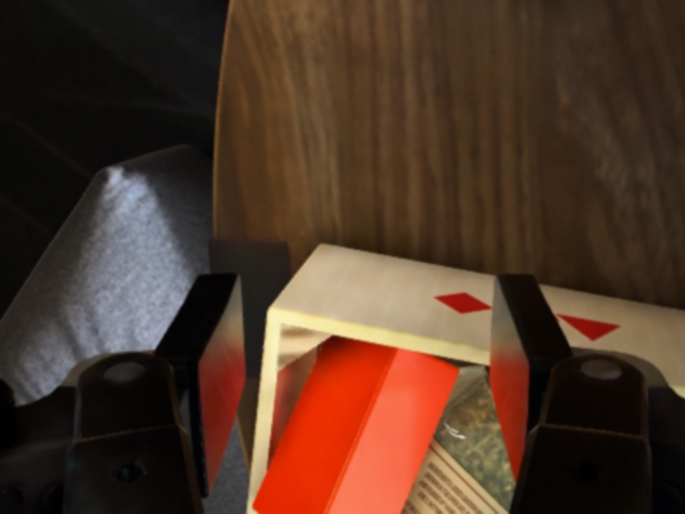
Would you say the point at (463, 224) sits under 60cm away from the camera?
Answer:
Yes.
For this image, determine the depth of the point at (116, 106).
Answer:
Somewhere near 141.1cm.
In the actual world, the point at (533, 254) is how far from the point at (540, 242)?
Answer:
approx 0.5cm
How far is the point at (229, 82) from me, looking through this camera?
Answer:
Somewhere near 28.2cm.
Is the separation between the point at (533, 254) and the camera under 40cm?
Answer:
Yes.
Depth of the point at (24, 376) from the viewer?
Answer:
Close to 112.2cm.
